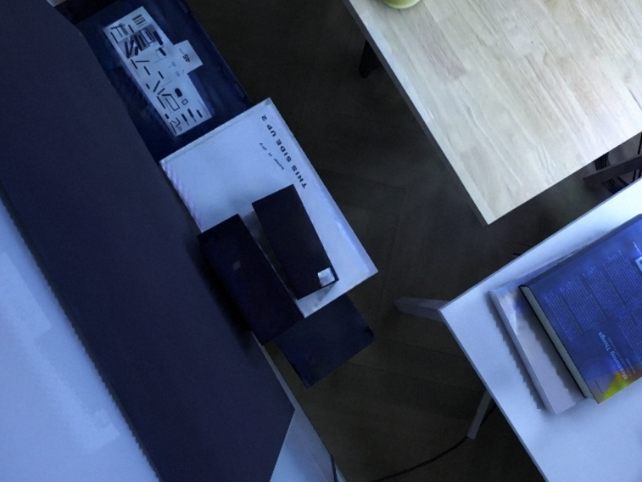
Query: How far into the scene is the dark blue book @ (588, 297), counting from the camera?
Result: about 33.8 inches
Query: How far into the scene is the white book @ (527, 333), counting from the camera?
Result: about 35.2 inches
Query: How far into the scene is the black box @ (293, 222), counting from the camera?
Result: about 40.3 inches
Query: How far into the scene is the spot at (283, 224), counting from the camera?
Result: about 40.2 inches
